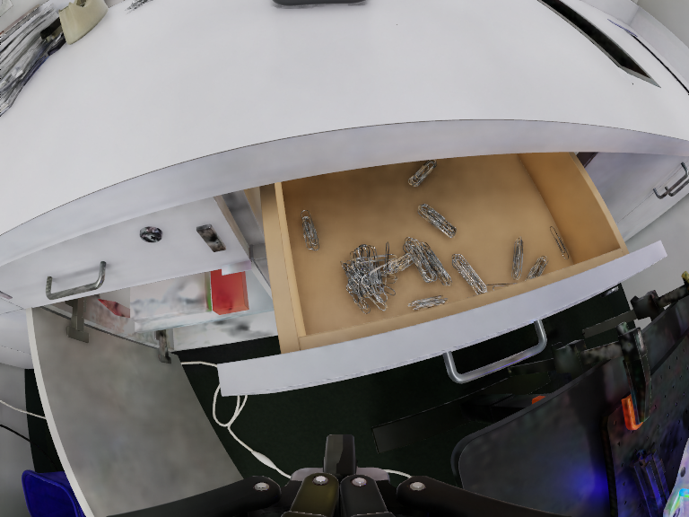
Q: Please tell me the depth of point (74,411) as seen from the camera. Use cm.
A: 29.3 centimeters
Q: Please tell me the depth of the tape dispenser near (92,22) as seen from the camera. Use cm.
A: 29.1 centimeters
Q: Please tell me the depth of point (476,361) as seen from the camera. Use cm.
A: 91.7 centimeters
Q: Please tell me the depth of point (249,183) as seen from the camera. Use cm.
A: 18.5 centimeters
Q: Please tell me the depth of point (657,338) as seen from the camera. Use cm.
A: 22.2 centimeters
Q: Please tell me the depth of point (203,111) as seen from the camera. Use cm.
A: 17.0 centimeters
